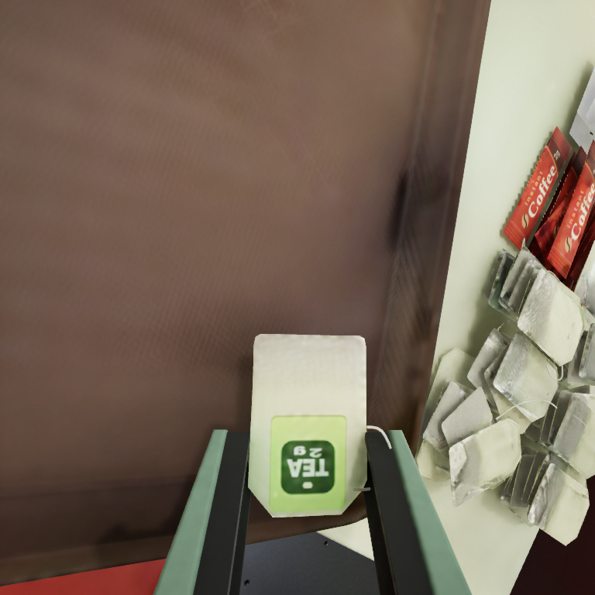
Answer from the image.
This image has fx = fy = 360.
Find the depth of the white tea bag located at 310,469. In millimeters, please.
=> Approximately 119 mm.
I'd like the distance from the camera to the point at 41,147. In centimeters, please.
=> I'd estimate 12.8 cm.
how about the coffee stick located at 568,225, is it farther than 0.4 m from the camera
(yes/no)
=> no
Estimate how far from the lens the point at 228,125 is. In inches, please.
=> The camera is 6.2 in from the point at 228,125.
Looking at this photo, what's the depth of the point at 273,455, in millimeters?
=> 119 mm, roughly.
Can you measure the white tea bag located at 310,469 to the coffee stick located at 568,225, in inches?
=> Close to 9.3 in.
